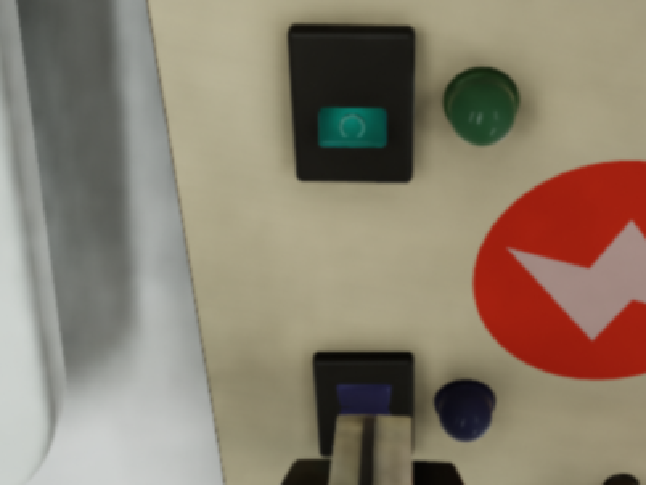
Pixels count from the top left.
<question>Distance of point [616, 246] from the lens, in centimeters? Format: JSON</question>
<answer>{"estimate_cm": 13.8}</answer>
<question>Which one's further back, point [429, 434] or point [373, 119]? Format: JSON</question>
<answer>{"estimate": "point [429, 434]"}</answer>
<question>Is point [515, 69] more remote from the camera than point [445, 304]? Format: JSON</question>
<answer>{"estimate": false}</answer>
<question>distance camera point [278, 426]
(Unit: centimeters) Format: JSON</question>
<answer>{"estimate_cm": 16.4}</answer>
